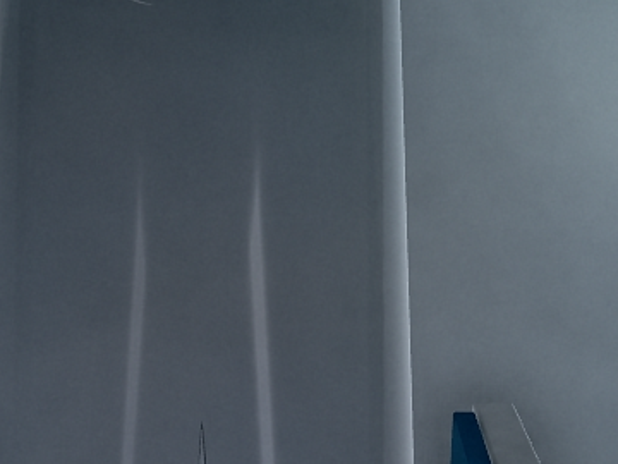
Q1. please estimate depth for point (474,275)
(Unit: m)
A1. 0.219 m

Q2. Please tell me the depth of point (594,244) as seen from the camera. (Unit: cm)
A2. 22.0 cm

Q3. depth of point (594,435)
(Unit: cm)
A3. 21.3 cm

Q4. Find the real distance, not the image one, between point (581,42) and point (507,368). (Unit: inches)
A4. 2.4 in

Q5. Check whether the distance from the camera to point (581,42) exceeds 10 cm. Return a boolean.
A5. True

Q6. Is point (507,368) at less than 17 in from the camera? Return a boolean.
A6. True

